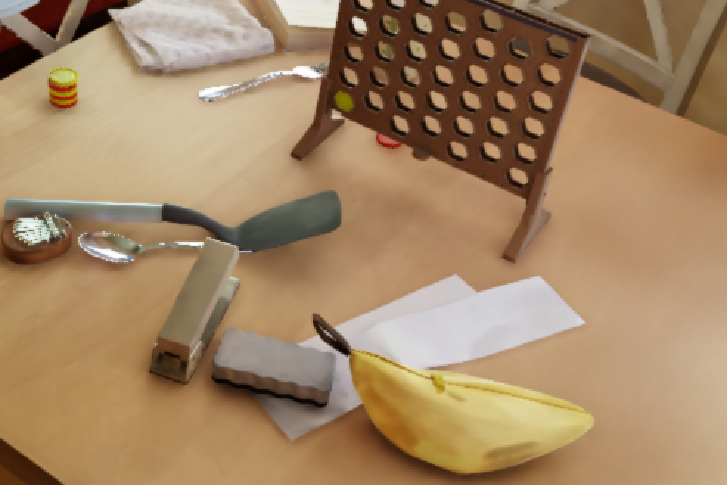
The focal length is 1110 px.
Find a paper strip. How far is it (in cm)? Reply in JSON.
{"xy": [451, 323], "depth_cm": 106.0}
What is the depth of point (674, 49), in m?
2.14
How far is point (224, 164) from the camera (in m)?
1.23
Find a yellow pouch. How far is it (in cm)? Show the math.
Pixel: (468, 423)
Edge pixels: (421, 459), (451, 373)
Span in the image = sqrt((451 - 421)^2 + (459 - 373)^2) = 91 px
Actual span ≈ 7.8 cm
Distance = focal length * actual span / span in the image = 1110 * 7.8 / 91 = 95.1 cm
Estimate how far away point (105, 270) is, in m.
1.07
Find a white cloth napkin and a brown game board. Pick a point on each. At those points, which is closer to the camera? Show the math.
White cloth napkin: pixel (208, 8), depth ≈ 144.2 cm
Brown game board: pixel (561, 92), depth ≈ 107.2 cm
Depths: 107.2 < 144.2
Closer: brown game board
